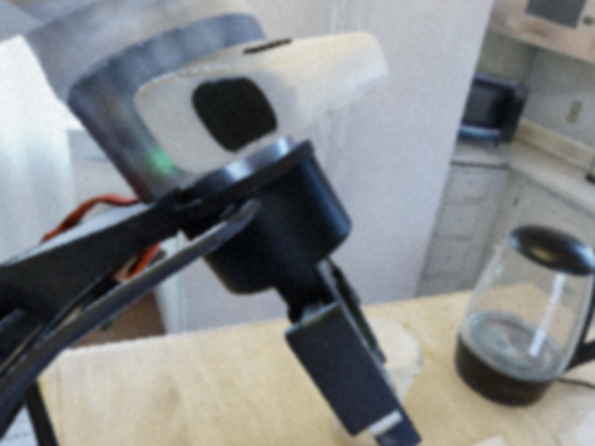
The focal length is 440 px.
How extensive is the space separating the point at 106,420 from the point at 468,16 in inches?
58.58

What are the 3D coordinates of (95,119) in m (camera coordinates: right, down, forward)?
(-0.067, -0.035, 0.208)

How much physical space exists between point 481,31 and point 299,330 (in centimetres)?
158.6

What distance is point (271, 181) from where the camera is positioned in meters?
0.208

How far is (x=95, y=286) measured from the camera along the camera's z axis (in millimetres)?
204

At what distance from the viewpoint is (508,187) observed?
1.918m

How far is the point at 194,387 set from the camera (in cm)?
50.5

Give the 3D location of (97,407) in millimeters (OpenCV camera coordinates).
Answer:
(-175, 185, 479)

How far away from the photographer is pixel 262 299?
163.5 centimetres

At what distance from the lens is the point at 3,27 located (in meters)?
0.147

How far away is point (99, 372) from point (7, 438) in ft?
4.081

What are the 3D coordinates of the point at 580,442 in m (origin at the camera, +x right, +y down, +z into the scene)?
(0.341, 0.267, 0.421)

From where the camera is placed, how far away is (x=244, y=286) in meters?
0.222

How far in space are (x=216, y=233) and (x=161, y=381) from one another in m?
0.416

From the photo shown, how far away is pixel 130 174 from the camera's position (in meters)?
0.215

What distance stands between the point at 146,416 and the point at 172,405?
0.079 feet

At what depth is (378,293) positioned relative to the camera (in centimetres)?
181.2
